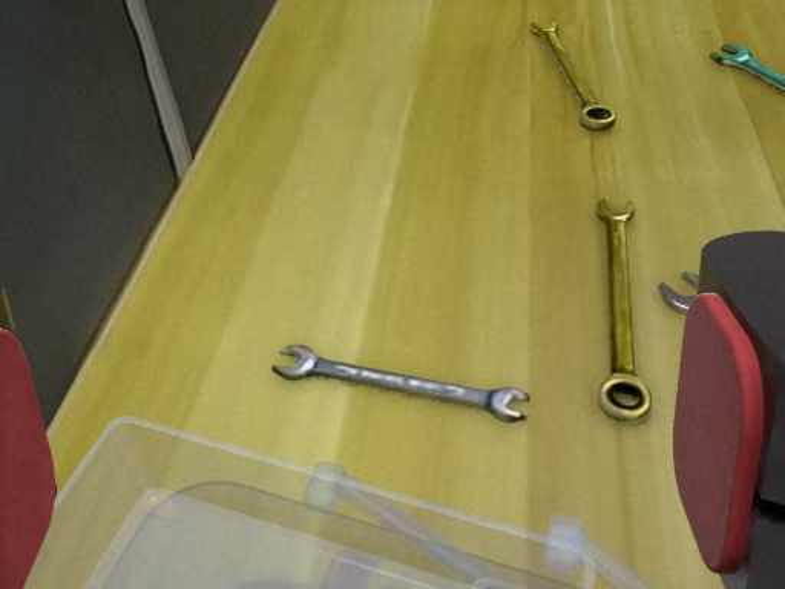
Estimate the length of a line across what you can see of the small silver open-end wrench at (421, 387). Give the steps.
Real size: about 10.0 cm
Endpoints: (297, 363), (505, 403)
Apparent size = sqrt((505 - 297)^2 + (403 - 363)^2) = 212 px
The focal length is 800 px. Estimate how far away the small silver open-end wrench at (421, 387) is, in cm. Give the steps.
Depth = focal length * real size / apparent size = 800 * 10.0 / 212 = 37.7 cm
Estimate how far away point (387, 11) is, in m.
0.673
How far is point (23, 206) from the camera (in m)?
0.351
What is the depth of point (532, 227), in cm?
45.3
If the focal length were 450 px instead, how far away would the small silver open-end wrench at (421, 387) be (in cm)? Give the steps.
Depth = focal length * real size / apparent size = 450 * 10.0 / 212 = 21.2 cm
